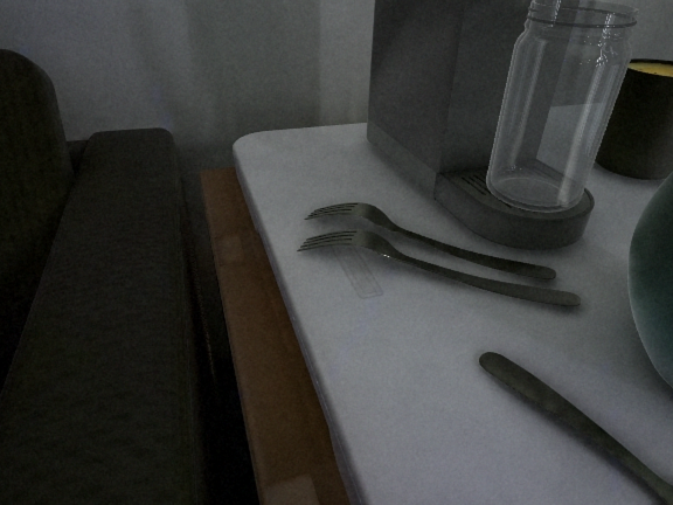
Guess how far pixel <330, 292> is from the lens.
1) 0.636 metres
2) 0.317 metres
2)

Quick one: depth of the silver fork @ <369, 209>?
1) 0.755 metres
2) 0.374 metres
3) 0.185 metres
2)

Range to the clear glass jar @ <561, 64>?
1) 0.594 metres
2) 0.294 metres
2)

Which of the two, the silver spoon @ <560, 406> or pixel <399, 8>, is further from the camera?
1) pixel <399, 8>
2) the silver spoon @ <560, 406>
1)

i need the depth for pixel <249, 256>
1) 0.176 metres
2) 0.648 metres
3) 0.420 metres
4) 0.272 metres
3)

Can you tell how far pixel <56, 312> is from the camera?
1) 0.367 metres
2) 0.708 metres
1)

